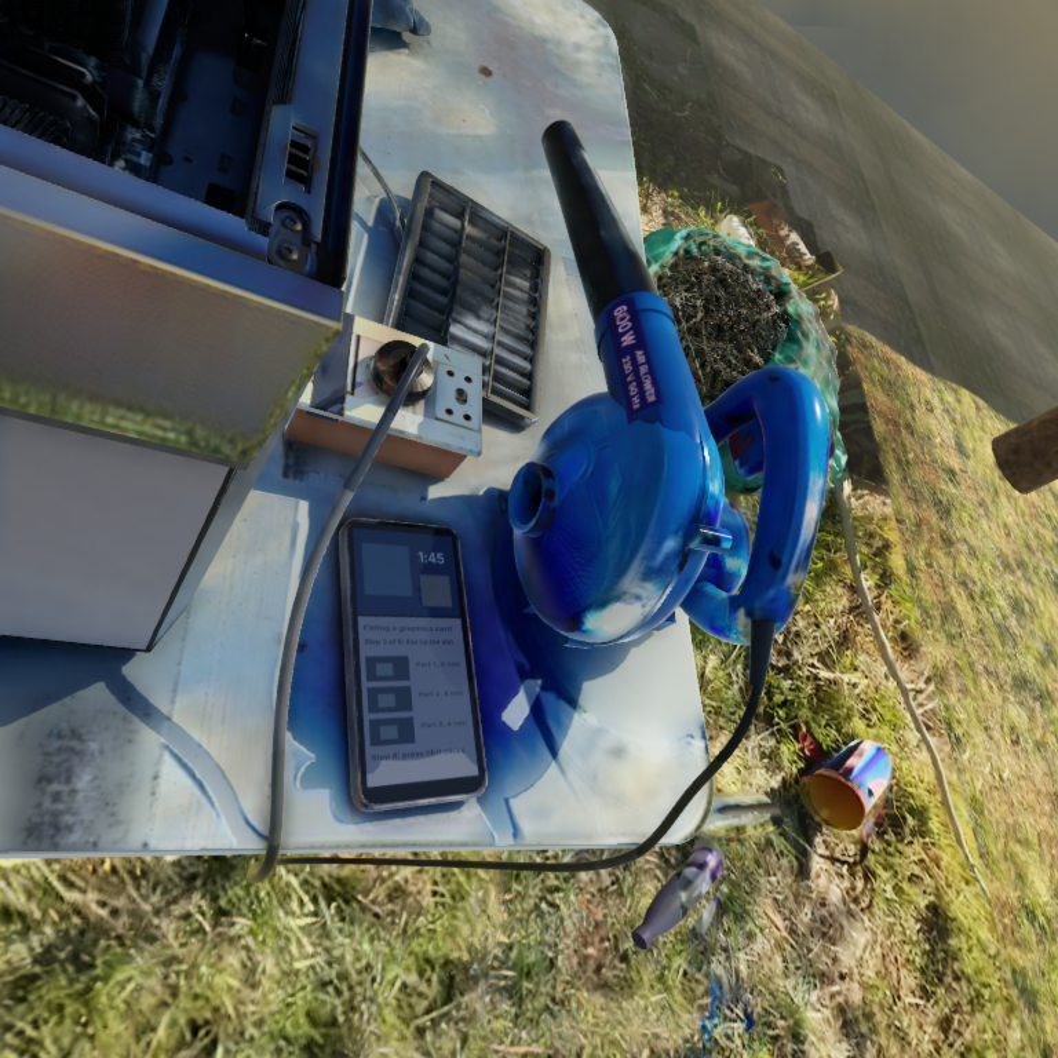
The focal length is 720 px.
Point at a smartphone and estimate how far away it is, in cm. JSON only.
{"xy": [442, 743], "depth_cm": 38.9}
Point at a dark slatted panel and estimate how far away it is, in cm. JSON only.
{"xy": [441, 274], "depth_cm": 53.2}
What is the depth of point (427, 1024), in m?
0.982
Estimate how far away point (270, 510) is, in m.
0.404
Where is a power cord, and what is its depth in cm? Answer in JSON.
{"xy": [390, 368], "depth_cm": 40.9}
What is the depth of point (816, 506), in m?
0.392
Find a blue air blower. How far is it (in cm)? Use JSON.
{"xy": [623, 551], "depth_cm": 36.4}
